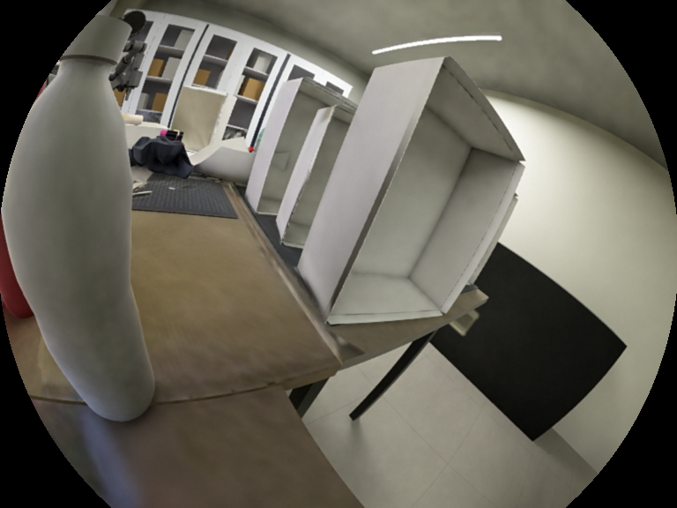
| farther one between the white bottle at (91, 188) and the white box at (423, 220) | the white box |
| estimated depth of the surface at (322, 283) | 28.4 cm |
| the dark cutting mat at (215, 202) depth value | 45.9 cm |
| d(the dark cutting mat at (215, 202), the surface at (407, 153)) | 40.1 cm |
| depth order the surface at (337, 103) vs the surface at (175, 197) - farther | the surface at (337, 103) |
